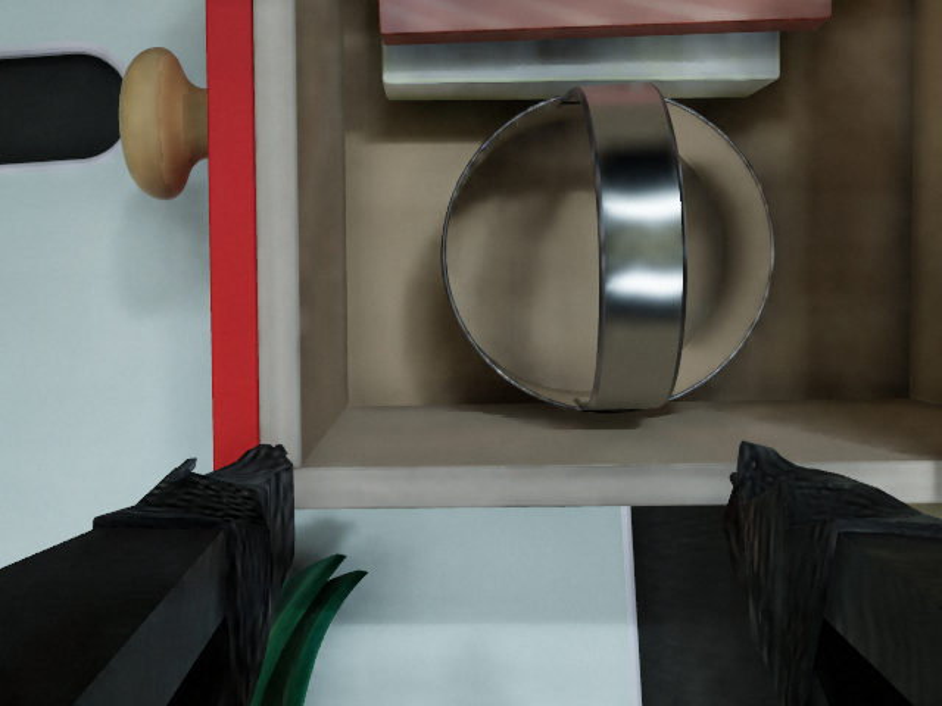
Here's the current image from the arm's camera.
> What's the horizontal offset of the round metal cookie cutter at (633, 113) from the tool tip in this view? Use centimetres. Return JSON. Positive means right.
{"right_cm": 2.0}
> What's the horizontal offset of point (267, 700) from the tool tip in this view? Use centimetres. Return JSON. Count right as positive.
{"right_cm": -4.0}
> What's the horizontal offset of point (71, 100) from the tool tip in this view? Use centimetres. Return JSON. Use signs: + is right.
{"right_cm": -8.5}
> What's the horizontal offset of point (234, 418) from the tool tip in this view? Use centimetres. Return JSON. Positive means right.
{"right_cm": -3.5}
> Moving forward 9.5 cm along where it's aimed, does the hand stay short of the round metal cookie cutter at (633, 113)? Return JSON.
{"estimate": false}
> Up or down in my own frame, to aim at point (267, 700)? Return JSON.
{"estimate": "down"}
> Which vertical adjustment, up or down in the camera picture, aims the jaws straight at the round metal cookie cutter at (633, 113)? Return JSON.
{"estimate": "up"}
